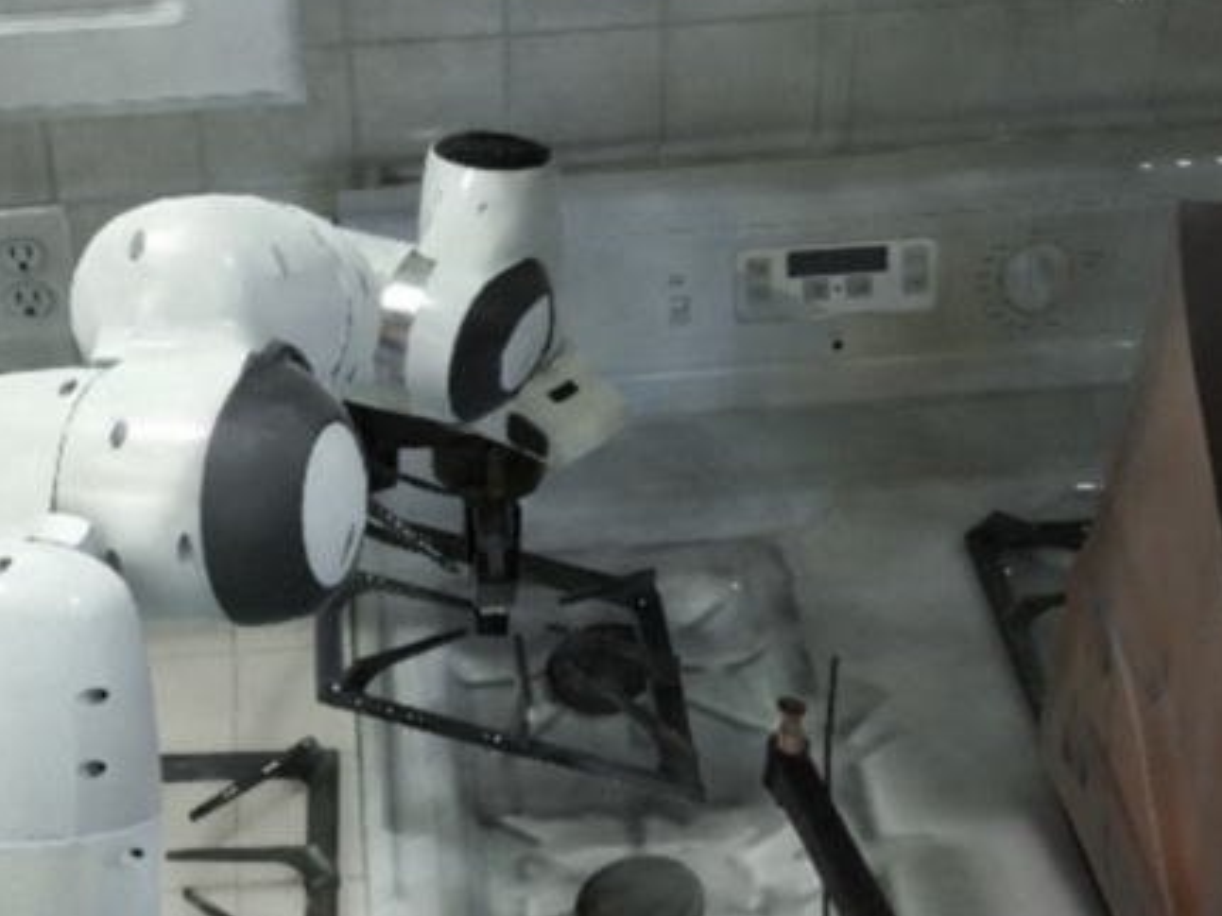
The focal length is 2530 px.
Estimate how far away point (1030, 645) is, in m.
1.750
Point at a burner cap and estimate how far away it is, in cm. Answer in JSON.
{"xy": [659, 889], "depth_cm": 158.6}
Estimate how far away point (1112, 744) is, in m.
1.486
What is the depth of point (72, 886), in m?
0.972
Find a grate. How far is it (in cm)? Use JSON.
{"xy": [679, 744], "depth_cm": 161.0}
